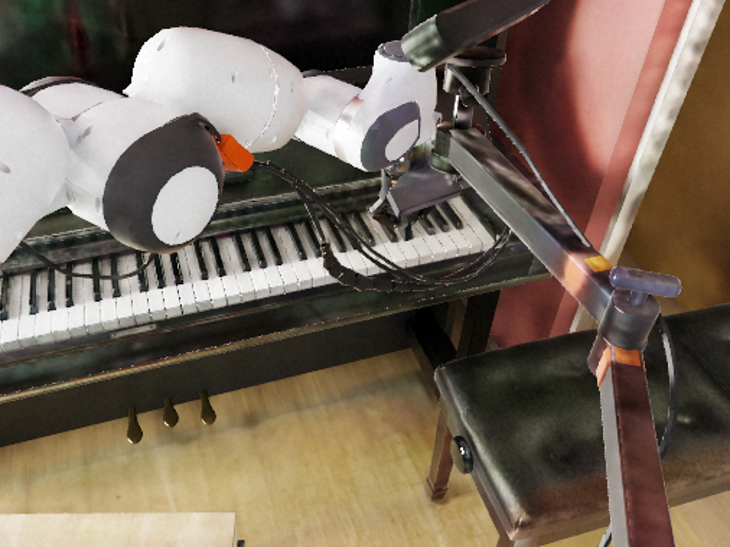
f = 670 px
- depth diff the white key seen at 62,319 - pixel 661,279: 0.6 m
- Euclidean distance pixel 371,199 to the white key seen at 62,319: 0.6 m
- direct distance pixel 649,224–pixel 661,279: 2.0 m
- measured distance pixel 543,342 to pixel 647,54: 0.6 m
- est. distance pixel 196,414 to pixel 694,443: 1.2 m
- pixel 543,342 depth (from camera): 1.4 m
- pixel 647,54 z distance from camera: 1.1 m
